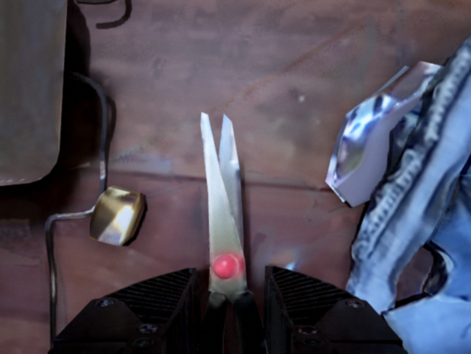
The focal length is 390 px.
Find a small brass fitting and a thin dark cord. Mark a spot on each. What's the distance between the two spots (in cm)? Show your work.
Small brass fitting: pixel (112, 209), depth: about 21.0 cm
Thin dark cord: pixel (51, 290), depth: about 22.4 cm
Offset in the image plane: about 6.2 cm
Depth offset = 22.4 - 21.0 = 1.4 cm
Total distance = sqrt(offset in the image plane^2 + depth offset^2) = sqrt(6.2^2 + 1.4^2) = 6.4 cm
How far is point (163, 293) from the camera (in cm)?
12.2
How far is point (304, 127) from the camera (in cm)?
22.7
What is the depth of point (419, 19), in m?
0.227
